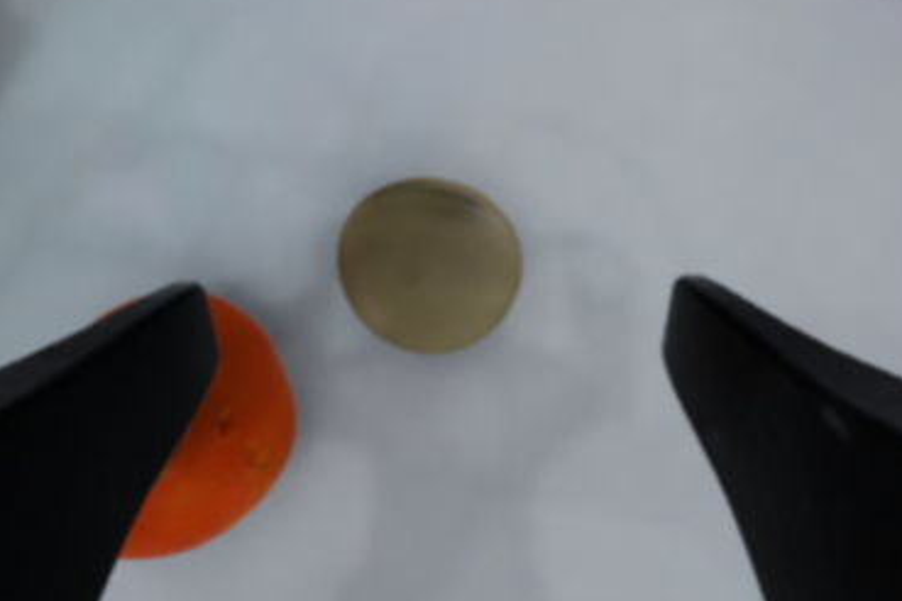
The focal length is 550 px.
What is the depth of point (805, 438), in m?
0.07
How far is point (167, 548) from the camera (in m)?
0.17
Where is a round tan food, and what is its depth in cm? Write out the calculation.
Pixel: (470, 265)
Opposite edges: (337, 266), (522, 266)
Apparent size = 522 − 337 = 185 px
Actual size ≈ 6.8 cm
Depth = focal length × actual size ÷ apparent size = 550 × 6.8 ÷ 185 = 20.2 cm
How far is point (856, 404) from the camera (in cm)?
6.6
